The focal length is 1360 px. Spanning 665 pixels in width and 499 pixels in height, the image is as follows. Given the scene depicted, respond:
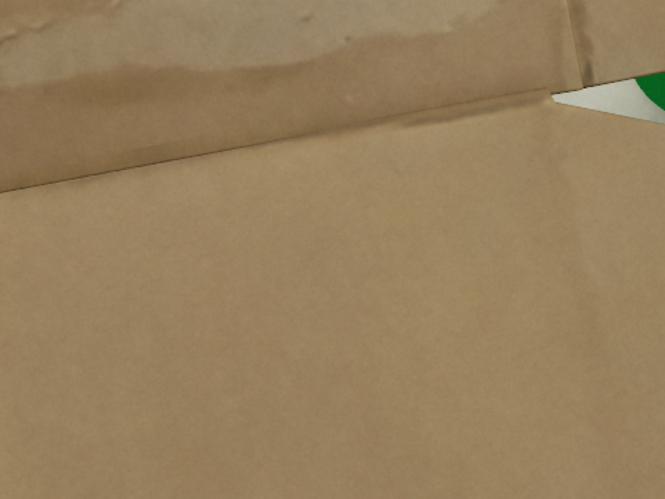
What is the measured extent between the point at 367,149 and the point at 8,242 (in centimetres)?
7.6

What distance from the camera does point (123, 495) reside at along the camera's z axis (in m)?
0.264

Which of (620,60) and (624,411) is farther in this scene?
(620,60)

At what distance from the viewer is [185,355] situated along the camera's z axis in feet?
0.889

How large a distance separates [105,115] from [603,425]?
0.388 ft

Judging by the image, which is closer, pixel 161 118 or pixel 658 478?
pixel 658 478

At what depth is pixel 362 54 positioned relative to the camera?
282mm

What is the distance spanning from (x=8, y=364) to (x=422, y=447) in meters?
0.084

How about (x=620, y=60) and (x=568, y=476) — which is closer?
(x=568, y=476)

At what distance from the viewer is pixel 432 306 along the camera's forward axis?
27.2 centimetres

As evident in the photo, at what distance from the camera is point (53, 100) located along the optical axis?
279 millimetres

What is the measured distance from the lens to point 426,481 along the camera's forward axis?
0.262 m

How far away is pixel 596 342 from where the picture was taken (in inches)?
10.56

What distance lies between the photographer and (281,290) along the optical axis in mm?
274

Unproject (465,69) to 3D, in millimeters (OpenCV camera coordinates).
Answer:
(28, -38, 284)

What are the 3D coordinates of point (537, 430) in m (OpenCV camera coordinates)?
(0.040, 0.035, 0.264)

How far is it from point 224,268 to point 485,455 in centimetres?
6.4

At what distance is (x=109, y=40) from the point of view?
0.277m

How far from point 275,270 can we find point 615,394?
7.2 cm

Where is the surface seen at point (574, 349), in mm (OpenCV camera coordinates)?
(48, 20, 268)

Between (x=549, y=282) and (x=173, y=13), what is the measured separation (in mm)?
94
